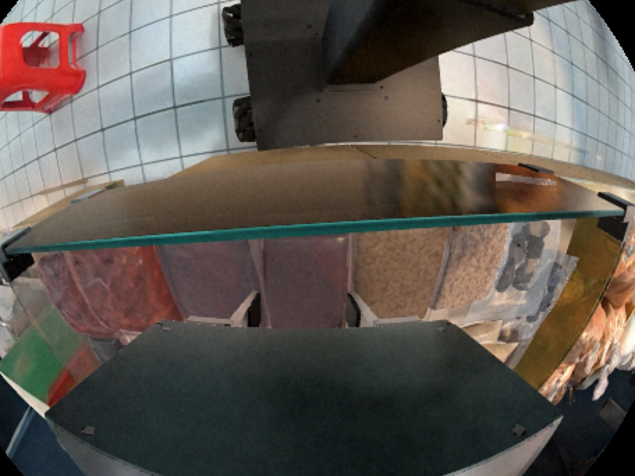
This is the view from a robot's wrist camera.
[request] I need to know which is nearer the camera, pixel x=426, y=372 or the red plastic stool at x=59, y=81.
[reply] pixel x=426, y=372
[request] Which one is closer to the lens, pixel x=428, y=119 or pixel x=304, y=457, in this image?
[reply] pixel x=304, y=457
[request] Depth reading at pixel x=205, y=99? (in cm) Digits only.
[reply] 79.8
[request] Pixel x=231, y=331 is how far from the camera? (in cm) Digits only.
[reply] 10.5
